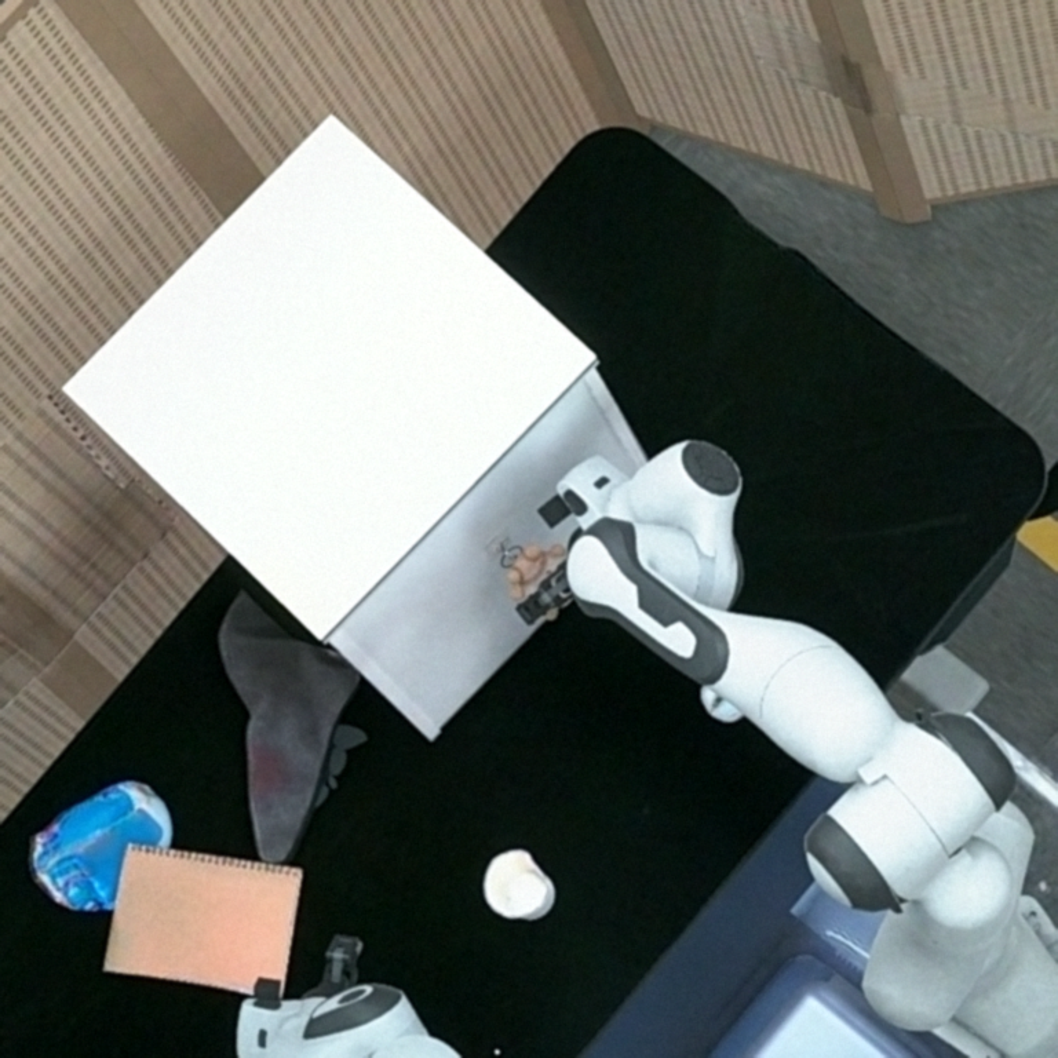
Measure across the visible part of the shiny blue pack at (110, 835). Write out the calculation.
Real span ≈ 17.0 cm
Edges: (49, 896), (154, 792)
Apparent span = sqrt((154 - 49)^2 + (896 - 792)^2) = 148 px
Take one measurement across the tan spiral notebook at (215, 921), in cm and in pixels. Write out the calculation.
Real span ≈ 20.7 cm
Edges: (116, 904), (291, 935)
Apparent span = sqrt((291 - 116)^2 + (935 - 904)^2) = 178 px
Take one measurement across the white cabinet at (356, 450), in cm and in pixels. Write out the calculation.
Real span ≈ 40.2 cm
Edges: (245, 567), (516, 284)
Apparent span = sqrt((516 - 245)^2 + (567 - 284)^2) = 392 px
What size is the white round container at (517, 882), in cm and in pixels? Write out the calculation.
Real span ≈ 6.7 cm
Edges: (492, 907), (539, 870)
Apparent span = sqrt((539 - 492)^2 + (907 - 870)^2) = 60 px
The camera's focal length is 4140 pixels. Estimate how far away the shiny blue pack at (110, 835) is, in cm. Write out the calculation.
Depth = focal length * real span / apparent span = 4140 * 17.0 / 148 = 475.5 cm
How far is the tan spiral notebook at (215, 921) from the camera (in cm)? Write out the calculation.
Depth = focal length * real span / apparent span = 4140 * 20.7 / 178 = 481.4 cm
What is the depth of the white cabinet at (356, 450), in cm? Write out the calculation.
Depth = focal length * real span / apparent span = 4140 * 40.2 / 392 = 424.6 cm
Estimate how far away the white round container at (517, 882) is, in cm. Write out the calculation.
Depth = focal length * real span / apparent span = 4140 * 6.7 / 60 = 462.3 cm
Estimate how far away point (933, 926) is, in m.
3.98
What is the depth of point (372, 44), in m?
4.78
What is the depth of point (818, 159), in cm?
547.6
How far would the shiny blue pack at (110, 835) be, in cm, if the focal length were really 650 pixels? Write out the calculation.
Depth = focal length * real span / apparent span = 650 * 17.0 / 148 = 74.7 cm
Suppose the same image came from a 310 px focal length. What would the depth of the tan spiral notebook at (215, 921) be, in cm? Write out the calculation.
Depth = focal length * real span / apparent span = 310 * 20.7 / 178 = 36.1 cm
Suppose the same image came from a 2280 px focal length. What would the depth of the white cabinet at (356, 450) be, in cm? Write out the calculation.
Depth = focal length * real span / apparent span = 2280 * 40.2 / 392 = 233.8 cm
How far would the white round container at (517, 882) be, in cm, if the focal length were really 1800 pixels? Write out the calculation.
Depth = focal length * real span / apparent span = 1800 * 6.7 / 60 = 201.0 cm
